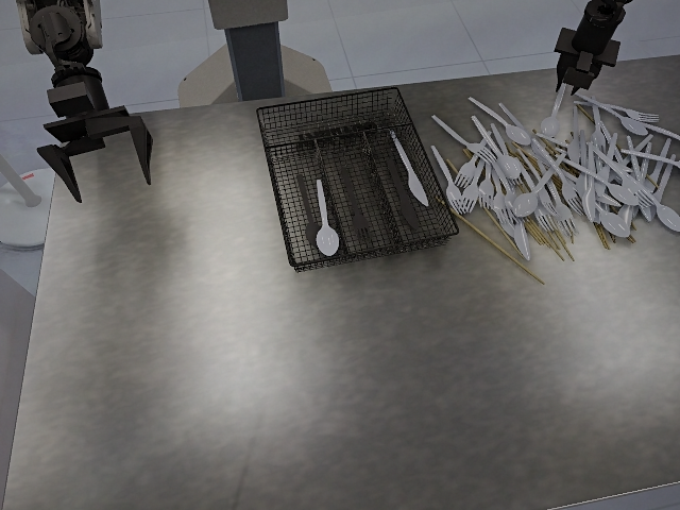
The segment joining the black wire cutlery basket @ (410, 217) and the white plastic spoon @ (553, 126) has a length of 342 mm.
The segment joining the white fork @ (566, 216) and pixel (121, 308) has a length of 711 mm.
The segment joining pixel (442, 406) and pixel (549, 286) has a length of 257 mm.
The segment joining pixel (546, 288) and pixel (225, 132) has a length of 607 mm.
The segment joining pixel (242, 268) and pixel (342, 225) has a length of 172 mm.
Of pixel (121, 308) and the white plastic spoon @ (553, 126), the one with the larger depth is the white plastic spoon @ (553, 126).
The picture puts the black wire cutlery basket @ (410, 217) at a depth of 803 mm.
